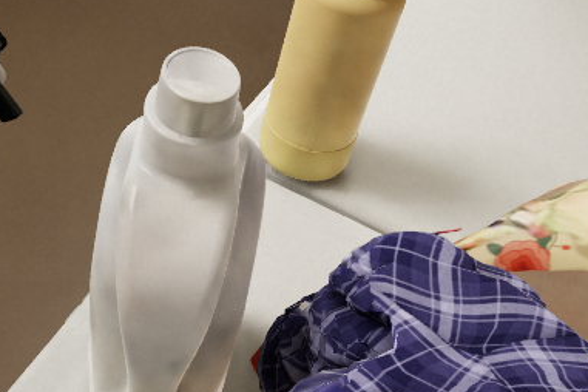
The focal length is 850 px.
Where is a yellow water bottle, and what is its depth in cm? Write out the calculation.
Position in the image: (327, 13)
Endpoints: (279, 57), (374, 87)
Size in pixels = sqrt((374 - 279)^2 + (87 - 57)^2) = 100 px
Real size: about 9.0 cm
Distance from the camera = focal length * real size / size in pixels = 850 * 9.0 / 100 = 76.5 cm
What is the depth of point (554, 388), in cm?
43.7
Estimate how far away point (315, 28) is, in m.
0.714
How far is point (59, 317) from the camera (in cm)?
202.7
